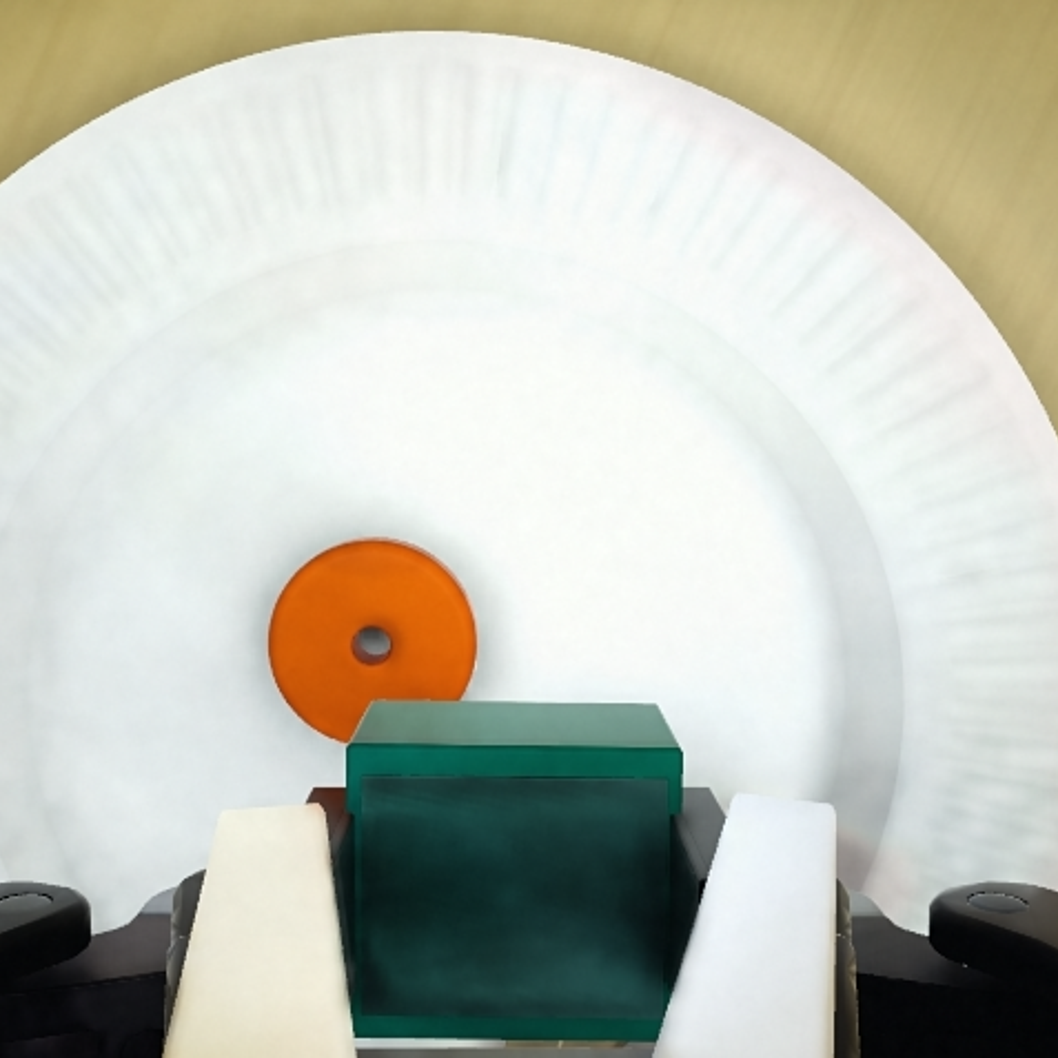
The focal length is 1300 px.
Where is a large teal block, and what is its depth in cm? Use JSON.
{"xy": [513, 890], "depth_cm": 15.6}
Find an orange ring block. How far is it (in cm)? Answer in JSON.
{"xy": [333, 608], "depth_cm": 22.2}
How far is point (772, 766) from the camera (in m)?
0.237
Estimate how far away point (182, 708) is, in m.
0.235
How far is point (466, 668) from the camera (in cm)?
22.3
